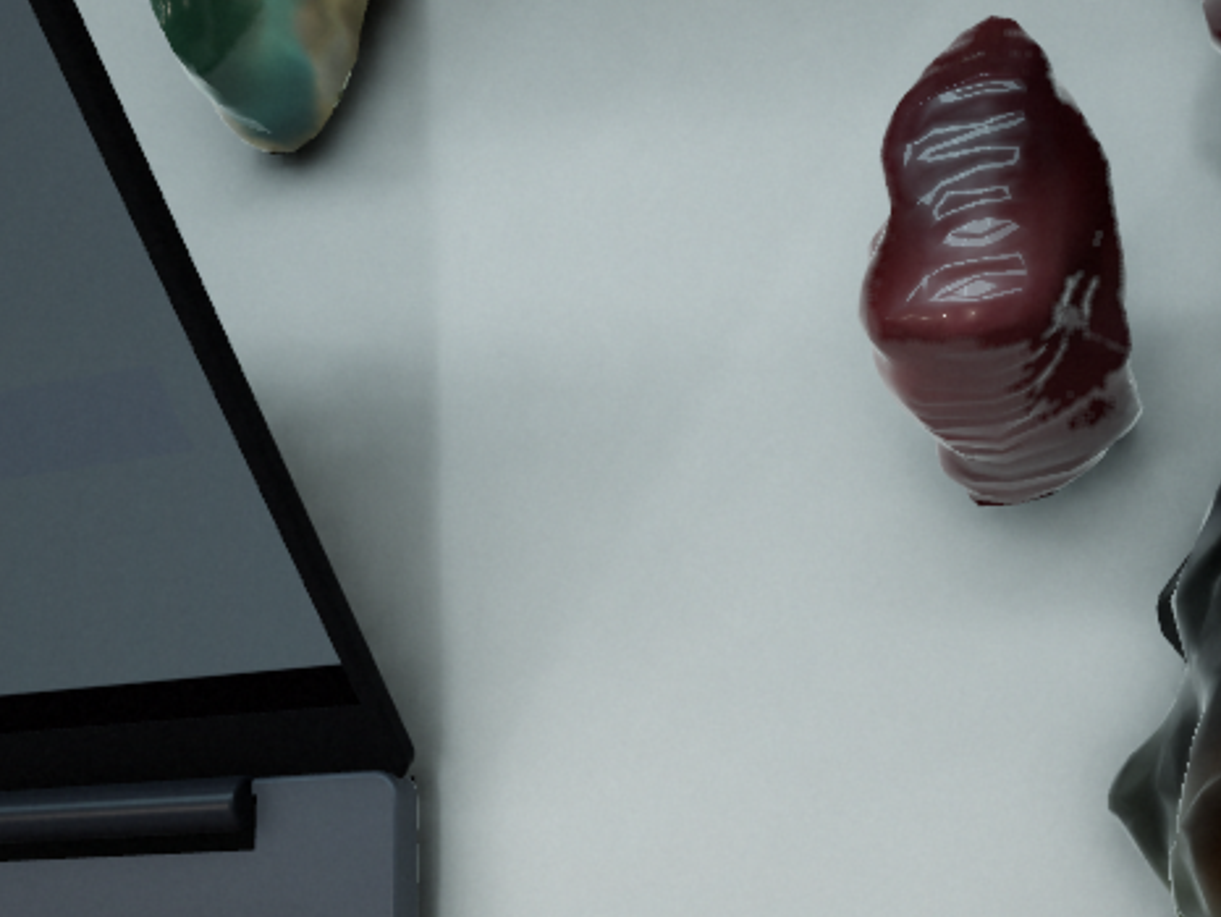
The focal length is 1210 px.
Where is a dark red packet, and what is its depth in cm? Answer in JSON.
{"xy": [957, 297], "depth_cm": 15.1}
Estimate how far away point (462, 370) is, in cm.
23.9
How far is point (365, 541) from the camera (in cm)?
23.9
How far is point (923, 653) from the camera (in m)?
0.20
